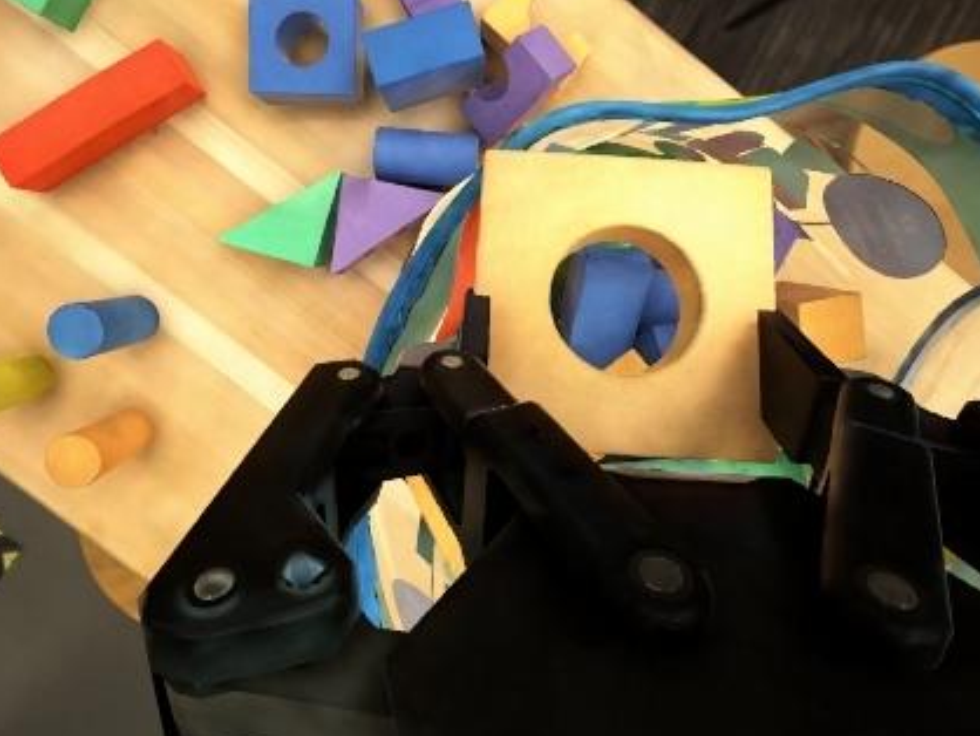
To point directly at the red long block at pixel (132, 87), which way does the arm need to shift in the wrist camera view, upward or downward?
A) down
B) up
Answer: B)
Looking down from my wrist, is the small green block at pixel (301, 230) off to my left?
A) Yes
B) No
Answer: A)
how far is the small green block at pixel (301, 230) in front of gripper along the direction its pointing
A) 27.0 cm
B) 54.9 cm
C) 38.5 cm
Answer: A)
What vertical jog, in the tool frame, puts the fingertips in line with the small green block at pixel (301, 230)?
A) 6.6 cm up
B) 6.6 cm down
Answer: B)
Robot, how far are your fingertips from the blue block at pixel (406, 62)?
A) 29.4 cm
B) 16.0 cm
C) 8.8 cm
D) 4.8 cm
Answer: A)
